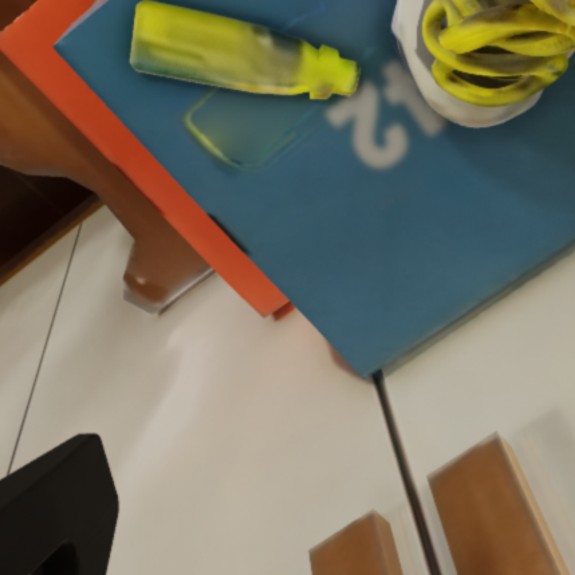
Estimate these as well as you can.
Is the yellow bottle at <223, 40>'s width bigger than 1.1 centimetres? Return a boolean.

true

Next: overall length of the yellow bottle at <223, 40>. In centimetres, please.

roughly 9.0 centimetres

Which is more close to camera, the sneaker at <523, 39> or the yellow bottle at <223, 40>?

the sneaker

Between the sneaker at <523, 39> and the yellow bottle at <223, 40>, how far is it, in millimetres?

roughly 120 millimetres

